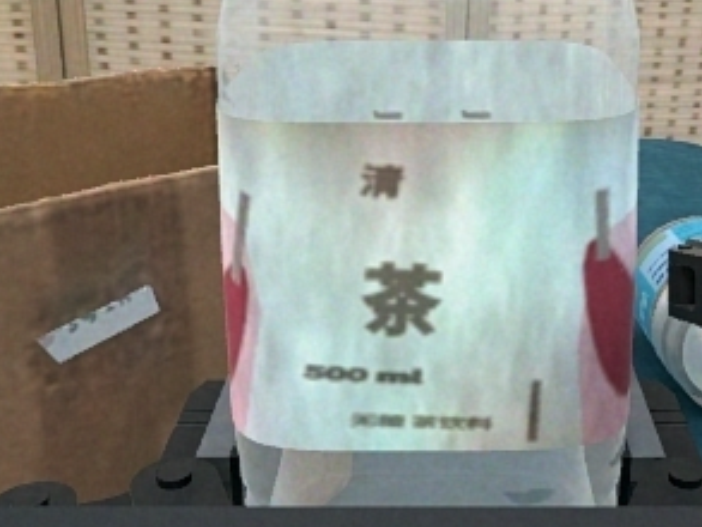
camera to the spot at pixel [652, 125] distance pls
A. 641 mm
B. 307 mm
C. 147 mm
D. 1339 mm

D. 1339 mm

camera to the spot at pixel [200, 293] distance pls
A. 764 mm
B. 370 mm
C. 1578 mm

B. 370 mm

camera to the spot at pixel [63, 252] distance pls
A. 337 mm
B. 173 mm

A. 337 mm

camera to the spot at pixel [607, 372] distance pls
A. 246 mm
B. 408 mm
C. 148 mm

C. 148 mm

